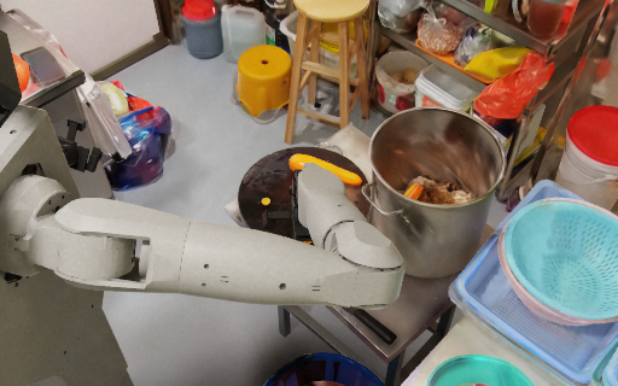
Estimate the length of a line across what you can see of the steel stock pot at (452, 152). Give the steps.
Real size ≈ 28.8 cm
Edge pixels: (371, 170), (488, 212)
Apparent size = √((488 - 371)² + (212 - 170)²) = 124 px
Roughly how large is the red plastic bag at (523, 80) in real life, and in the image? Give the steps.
Real size ≈ 28.0 cm
Edge pixels: (487, 116), (544, 60)
Apparent size = √((544 - 487)² + (116 - 60)²) = 80 px
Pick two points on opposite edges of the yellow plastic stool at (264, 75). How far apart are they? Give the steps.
Real size ≈ 29.6 cm
Edge pixels: (262, 110), (266, 44)
Apparent size = √((266 - 262)² + (110 - 44)²) = 66 px
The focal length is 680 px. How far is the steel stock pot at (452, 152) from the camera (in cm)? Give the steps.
Depth = focal length · real size / apparent size = 680 · 28.8 / 124 = 157.9 cm
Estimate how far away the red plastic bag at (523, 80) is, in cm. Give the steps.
Depth = focal length · real size / apparent size = 680 · 28.0 / 80 = 238.0 cm
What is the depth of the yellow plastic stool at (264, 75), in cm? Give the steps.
Depth = focal length · real size / apparent size = 680 · 29.6 / 66 = 305.0 cm
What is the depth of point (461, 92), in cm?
274.0
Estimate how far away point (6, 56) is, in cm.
100.4
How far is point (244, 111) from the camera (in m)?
3.138
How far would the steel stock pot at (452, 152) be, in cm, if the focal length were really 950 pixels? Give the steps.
Depth = focal length · real size / apparent size = 950 · 28.8 / 124 = 220.6 cm
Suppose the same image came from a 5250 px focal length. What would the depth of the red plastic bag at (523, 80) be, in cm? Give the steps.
Depth = focal length · real size / apparent size = 5250 · 28.0 / 80 = 1837.5 cm
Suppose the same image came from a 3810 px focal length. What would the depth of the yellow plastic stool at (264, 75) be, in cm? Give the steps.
Depth = focal length · real size / apparent size = 3810 · 29.6 / 66 = 1708.7 cm
